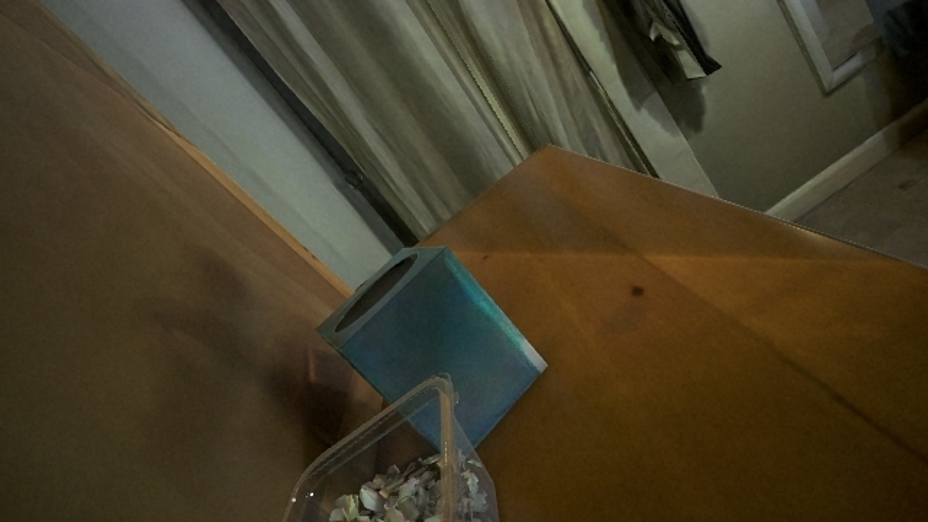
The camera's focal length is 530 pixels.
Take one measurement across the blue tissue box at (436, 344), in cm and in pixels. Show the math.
Real span ≈ 15.7 cm
Edges: (371, 278), (505, 413)
Apparent span = √((505 − 371)² + (413 − 278)²) = 190 px
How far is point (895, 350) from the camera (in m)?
0.25
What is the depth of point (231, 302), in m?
0.48
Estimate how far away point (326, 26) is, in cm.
155.9
